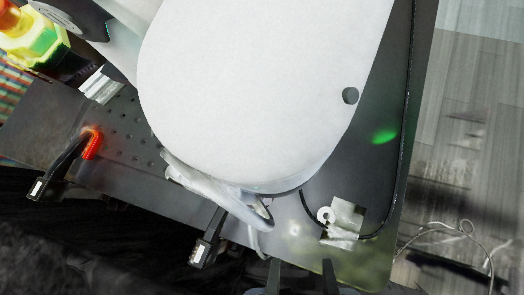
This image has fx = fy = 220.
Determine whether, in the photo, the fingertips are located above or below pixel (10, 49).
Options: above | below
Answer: below
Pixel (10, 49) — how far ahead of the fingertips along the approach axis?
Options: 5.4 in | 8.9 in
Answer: 5.4 in
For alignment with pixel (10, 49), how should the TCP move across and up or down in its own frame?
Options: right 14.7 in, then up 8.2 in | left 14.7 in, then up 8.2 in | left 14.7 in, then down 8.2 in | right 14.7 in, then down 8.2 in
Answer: left 14.7 in, then up 8.2 in
